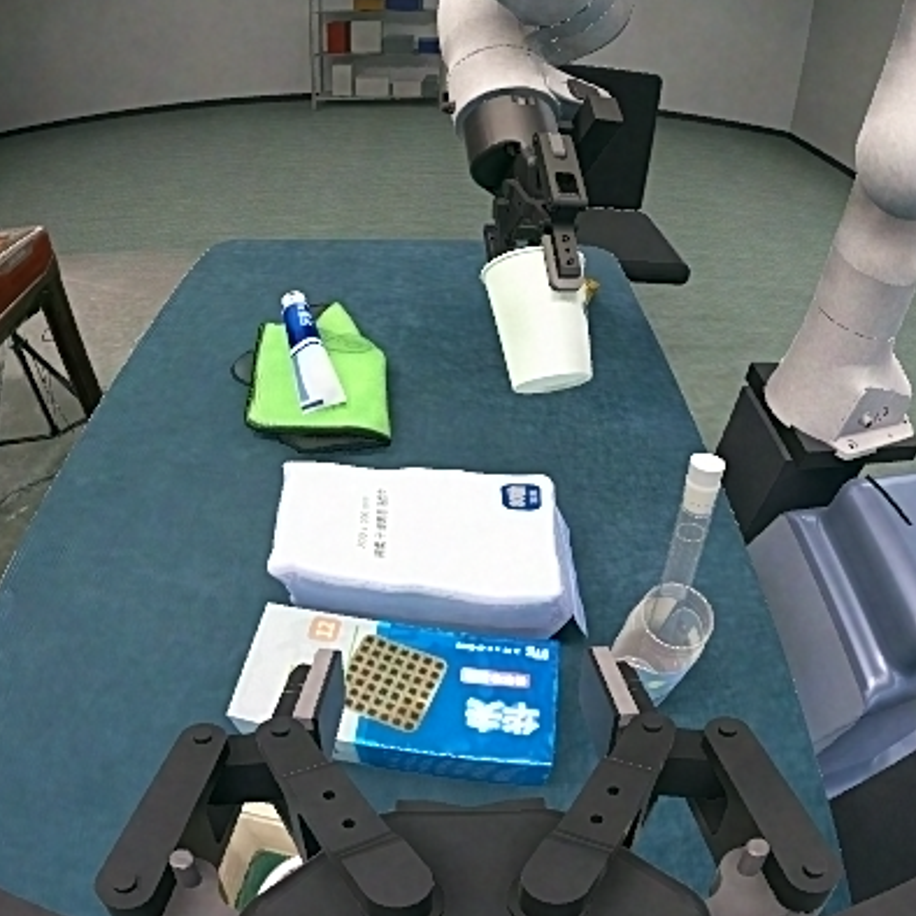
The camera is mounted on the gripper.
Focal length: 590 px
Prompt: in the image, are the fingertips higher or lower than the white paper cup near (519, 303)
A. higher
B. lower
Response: B

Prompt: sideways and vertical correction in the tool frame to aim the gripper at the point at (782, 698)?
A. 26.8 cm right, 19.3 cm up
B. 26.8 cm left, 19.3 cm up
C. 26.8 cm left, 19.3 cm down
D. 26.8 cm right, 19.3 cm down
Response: D

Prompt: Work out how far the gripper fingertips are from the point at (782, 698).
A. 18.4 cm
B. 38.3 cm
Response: B

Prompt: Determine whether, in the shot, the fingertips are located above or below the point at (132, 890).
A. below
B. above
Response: B

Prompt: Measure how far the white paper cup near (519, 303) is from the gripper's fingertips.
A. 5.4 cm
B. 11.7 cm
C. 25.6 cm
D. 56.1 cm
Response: C

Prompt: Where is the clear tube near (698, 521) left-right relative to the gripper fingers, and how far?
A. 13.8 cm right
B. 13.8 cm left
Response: A

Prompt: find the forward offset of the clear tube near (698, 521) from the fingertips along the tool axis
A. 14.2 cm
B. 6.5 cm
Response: A

